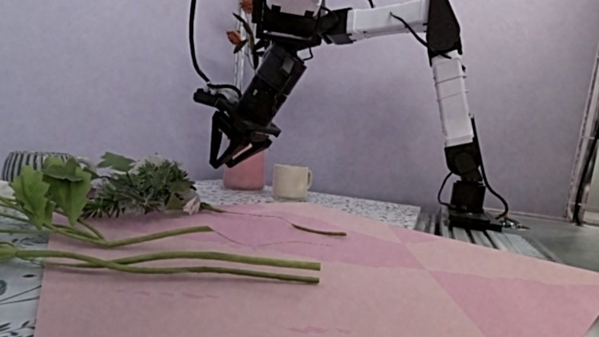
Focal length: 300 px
<question>Please estimate how far the white poppy spray near (30, 192) lies from the cream mug near (294, 178).
1) 79.3 cm 2) 52.5 cm 3) 23.1 cm 4) 34.8 cm</question>
<answer>2</answer>
<question>Find which of the cream mug near (294, 178) and the white poppy spray near (30, 192) lies farther from the camera.
1) the white poppy spray 2) the cream mug</question>
<answer>2</answer>
<question>For my lab report, what is the width of the cream mug near (294, 178)?
1) 15.2 cm 2) 8.7 cm</question>
<answer>2</answer>
<question>Tell me the distance from the viewpoint to the orange-red flower spray near (234, 34).
1) 87.6 cm 2) 43.5 cm</question>
<answer>1</answer>
